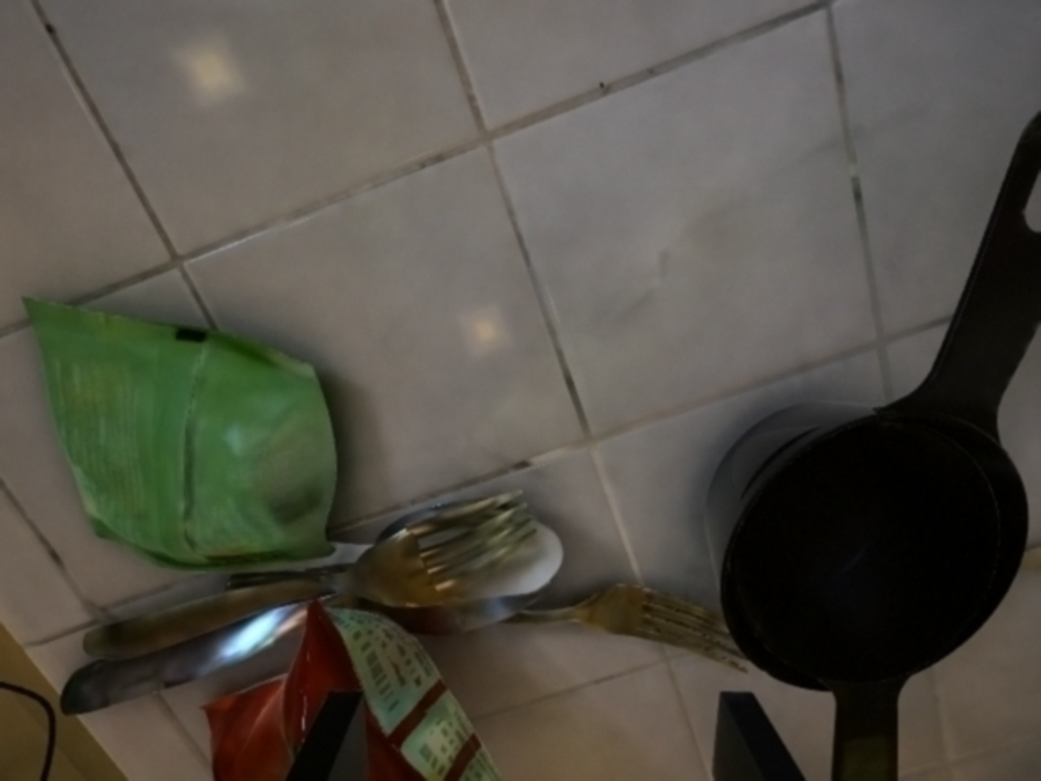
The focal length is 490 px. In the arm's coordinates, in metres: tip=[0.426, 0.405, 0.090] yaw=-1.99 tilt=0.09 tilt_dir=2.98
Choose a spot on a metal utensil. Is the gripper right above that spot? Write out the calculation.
Metal utensil: at (243, 633)
Going straight down, the gripper lands at: (529, 539)
Gap right in the picture ≈ -0.114 m
Gap up in the picture ≈ -0.047 m
Picture right, in the arm's axes = (cos(yaw), sin(yaw)) = (cos(-1.99), sin(-1.99)) = (-0.407, -0.913)
Picture up, in the arm's axes = (-sin(yaw), cos(yaw)) = (0.913, -0.407)
Move = gap right * picture right + gap up * picture up = -0.114 * (-0.407, -0.913) + (-0.047) * (0.913, -0.407) = (0.003, 0.123) m
Goal = tip + move = (0.426, 0.405) + (0.003, 0.123) = (0.429, 0.528) m
Length of the move = sqrt(0.003^2 + 0.123^2) = 0.123 m
Lined up (within 0.02 m)? 0.123 >= 0.02, so no
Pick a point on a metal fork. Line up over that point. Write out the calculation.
Metal fork: at (622, 607)
Going straight down, the gripper lands at: (529, 539)
Gap right in the picture ≈ 0.040 m
Gap up in the picture ≈ -0.046 m
Picture right, in the arm's axes = (cos(yaw), sin(yaw)) = (cos(-1.99), sin(-1.99)) = (-0.407, -0.913)
Picture up, in the arm's axes = (-sin(yaw), cos(yaw)) = (0.913, -0.407)
Move = gap right * picture right + gap up * picture up = 0.040 * (-0.407, -0.913) + (-0.046) * (0.913, -0.407) = (-0.058, -0.018) m
Goal = tip + move = (0.426, 0.405) + (-0.058, -0.018) = (0.368, 0.387) m
Length of the move = sqrt((-0.058)^2 + (-0.018)^2) = 0.061 m
Lined up before moving (within 0.02 m)? 0.061 >= 0.02, so no
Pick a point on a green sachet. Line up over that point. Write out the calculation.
Green sachet: at (160, 441)
Going straight down, the gripper lands at: (529, 539)
Gap right in the picture ≈ -0.119 m
Gap up in the picture ≈ 0.040 m
Picture right, in the arm's axes = (cos(yaw), sin(yaw)) = (cos(-1.99), sin(-1.99)) = (-0.407, -0.913)
Picture up, in the arm's axes = (-sin(yaw), cos(yaw)) = (0.913, -0.407)
Move = gap right * picture right + gap up * picture up = -0.119 * (-0.407, -0.913) + 0.040 * (0.913, -0.407) = (0.085, 0.092) m
Goal = tip + move = (0.426, 0.405) + (0.085, 0.092) = (0.511, 0.497) m
Length of the move = sqrt(0.085^2 + 0.092^2) = 0.125 m
Lined up before moving (within 0.02 m)? 0.125 >= 0.02, so no
